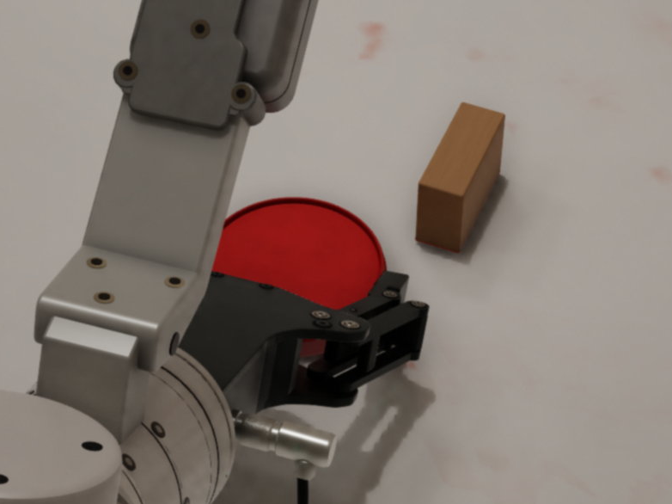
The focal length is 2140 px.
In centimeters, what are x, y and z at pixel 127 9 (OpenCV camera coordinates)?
(-8.2, -9.6, 84.7)

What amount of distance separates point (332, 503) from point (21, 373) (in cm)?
11.7

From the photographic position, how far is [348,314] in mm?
664

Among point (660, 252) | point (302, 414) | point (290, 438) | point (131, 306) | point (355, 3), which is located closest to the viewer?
point (131, 306)

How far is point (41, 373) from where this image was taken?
52.1 centimetres

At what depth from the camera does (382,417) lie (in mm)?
709

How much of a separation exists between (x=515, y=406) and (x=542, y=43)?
181 millimetres

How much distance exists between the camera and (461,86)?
818 millimetres

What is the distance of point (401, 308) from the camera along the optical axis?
0.686 metres

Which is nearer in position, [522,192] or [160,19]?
[160,19]

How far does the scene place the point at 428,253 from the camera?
0.759 meters

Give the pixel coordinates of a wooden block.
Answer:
(453, 170)

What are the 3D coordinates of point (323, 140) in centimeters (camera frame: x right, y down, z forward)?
(-0.5, -4.1, 79.7)

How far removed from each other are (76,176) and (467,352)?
16.2 centimetres

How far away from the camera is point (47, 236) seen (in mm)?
763

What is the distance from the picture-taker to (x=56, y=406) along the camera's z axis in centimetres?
49.4

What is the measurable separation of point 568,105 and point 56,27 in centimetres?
20.2

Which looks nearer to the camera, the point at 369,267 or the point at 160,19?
the point at 160,19
